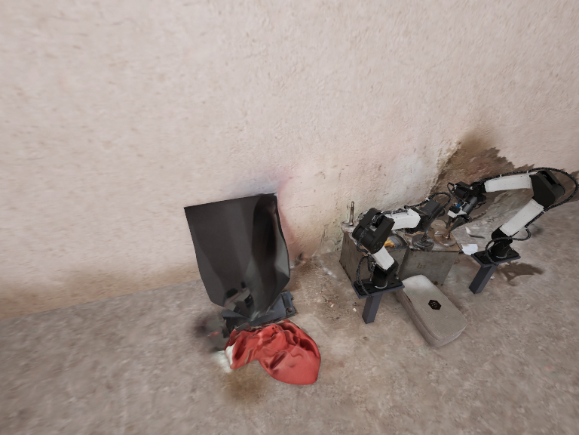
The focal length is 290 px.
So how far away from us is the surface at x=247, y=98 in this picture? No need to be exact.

1.1m from the camera.

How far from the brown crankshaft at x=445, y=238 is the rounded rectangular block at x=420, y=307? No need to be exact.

About 0.4m.

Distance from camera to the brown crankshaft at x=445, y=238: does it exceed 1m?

Yes.

